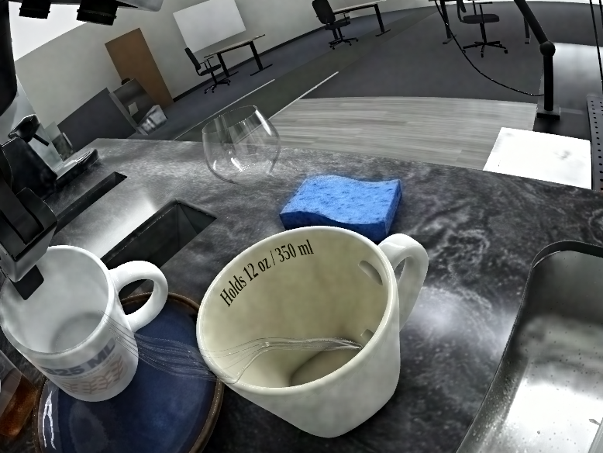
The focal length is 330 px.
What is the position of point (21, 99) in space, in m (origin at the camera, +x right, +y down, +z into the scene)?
(-1.459, -0.630, 1.148)

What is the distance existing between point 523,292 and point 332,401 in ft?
0.602

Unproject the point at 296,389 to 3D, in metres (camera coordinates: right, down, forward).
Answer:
(-0.001, 0.057, 0.105)

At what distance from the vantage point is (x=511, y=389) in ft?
0.865

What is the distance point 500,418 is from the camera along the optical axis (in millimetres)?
246

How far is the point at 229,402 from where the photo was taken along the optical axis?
8.65 inches

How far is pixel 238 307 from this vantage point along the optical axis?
17.7cm

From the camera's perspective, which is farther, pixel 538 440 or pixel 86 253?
pixel 538 440

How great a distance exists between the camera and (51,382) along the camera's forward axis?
241 millimetres

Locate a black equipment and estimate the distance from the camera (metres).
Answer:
(20,156), 0.813 metres

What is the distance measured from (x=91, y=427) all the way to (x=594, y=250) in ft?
1.528

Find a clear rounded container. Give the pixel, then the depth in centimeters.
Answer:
(253,150), 42.1 centimeters

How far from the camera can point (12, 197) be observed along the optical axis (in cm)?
9.4

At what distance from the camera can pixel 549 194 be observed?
0.871ft

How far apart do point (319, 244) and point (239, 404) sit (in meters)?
0.141

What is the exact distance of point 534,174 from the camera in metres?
0.452

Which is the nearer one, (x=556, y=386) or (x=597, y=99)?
(x=556, y=386)

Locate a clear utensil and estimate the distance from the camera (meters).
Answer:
[174,361], 0.099 meters

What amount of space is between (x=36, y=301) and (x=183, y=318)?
137 mm
